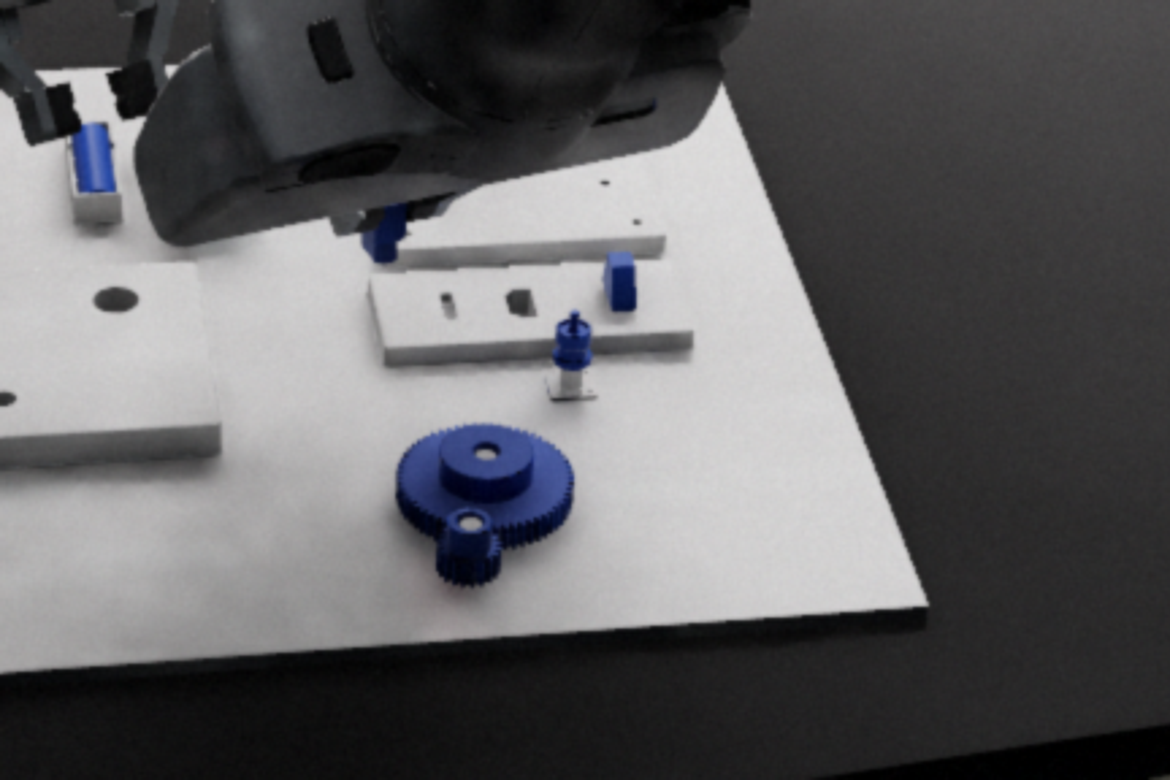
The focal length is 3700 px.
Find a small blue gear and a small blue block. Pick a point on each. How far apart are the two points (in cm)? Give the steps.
Small blue gear: at (475, 567), depth ≈ 125.4 cm
Small blue block: at (626, 272), depth ≈ 138.2 cm
Gap in the image plane ≈ 11.5 cm
Depth gap = 138.2 - 125.4 = 12.8 cm
Distance = sqrt(gap in the image plane^2 + depth gap^2) = sqrt(11.5^2 + 12.8^2) = 17.2 cm
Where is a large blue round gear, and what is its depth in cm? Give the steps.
Position in the image: (426, 480)
Opposite edges: (395, 473), (573, 495)
Span in pixels = sqrt((573 - 395)^2 + (495 - 473)^2) = 179 px
Real span ≈ 6.3 cm
Distance from the camera = focal length * real span / span in pixels = 3700 * 6.3 / 179 = 130.2 cm
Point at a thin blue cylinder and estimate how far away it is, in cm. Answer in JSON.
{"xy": [90, 166], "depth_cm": 143.3}
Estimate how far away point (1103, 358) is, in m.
1.410
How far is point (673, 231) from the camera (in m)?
1.450
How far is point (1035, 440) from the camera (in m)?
1.363
